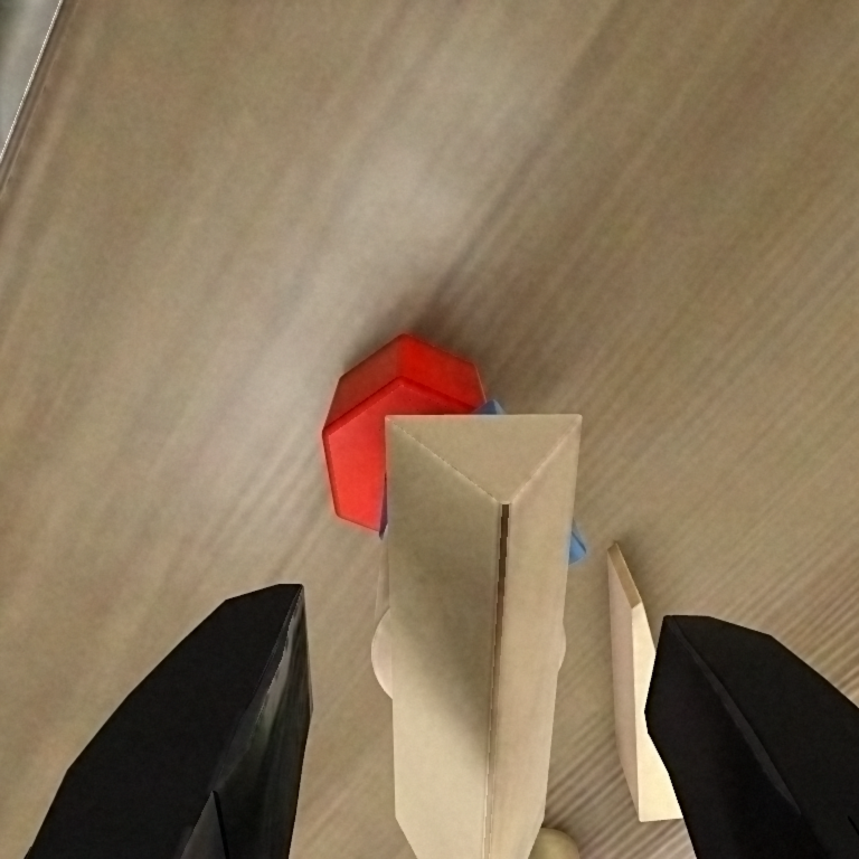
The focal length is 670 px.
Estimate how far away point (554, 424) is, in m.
0.083
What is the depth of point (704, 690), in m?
0.082
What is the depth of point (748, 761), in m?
0.071
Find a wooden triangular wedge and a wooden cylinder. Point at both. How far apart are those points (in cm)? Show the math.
Wooden triangular wedge: at (487, 682), depth ~ 7.5 cm
Wooden cylinder: at (384, 645), depth ~ 10.1 cm
Offset across the image ~ 1.4 cm
Depth offset = 10.1 - 7.5 = 2.6 cm
Distance = sqrt(offset across the image**2 + depth offset**2) = sqrt(1.4**2 + 2.6**2) = 3.0 cm
